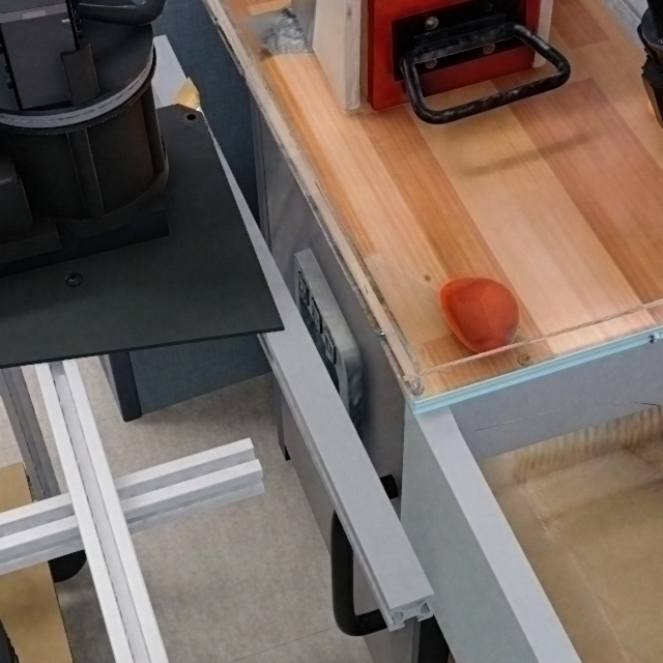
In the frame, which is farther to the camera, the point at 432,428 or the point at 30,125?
the point at 432,428

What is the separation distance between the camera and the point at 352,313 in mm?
835

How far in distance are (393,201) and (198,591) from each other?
559 mm

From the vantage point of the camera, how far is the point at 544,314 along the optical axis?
70.8 centimetres

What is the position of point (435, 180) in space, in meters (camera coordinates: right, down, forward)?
(0.062, -0.090, 0.778)

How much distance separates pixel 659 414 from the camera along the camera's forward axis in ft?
2.530

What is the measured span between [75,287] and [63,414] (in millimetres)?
72

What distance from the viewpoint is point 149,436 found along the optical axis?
4.308 ft

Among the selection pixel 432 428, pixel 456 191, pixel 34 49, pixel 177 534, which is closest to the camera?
pixel 34 49

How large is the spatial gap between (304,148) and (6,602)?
1.465ft

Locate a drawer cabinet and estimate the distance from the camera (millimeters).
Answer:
(326, 33), 809 millimeters

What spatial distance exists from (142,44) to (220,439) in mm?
742

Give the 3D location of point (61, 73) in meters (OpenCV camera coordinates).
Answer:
(-0.118, -0.113, 0.571)

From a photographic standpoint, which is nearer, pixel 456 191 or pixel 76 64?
pixel 76 64

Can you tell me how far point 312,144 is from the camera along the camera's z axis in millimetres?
800

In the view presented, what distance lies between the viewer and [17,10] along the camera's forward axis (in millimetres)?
550

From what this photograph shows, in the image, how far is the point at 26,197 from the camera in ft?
2.080

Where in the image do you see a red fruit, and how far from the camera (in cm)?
(487, 328), 66.3 cm

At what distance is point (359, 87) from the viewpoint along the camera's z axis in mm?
805
